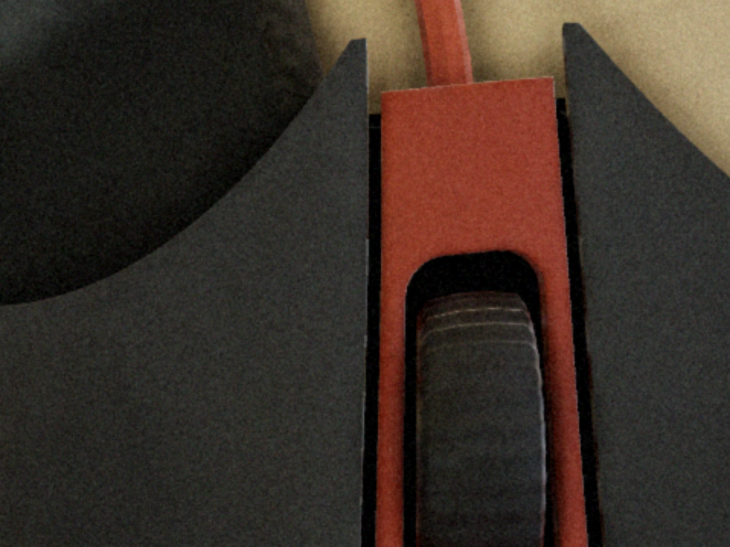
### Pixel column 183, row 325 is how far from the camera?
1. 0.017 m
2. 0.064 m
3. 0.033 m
2

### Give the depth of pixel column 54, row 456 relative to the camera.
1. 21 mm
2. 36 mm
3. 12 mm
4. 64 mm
4

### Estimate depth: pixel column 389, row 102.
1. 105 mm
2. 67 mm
2

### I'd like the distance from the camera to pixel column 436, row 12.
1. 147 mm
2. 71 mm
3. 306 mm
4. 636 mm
2

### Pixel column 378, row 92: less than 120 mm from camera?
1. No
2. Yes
2

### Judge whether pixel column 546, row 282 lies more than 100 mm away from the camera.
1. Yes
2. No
2

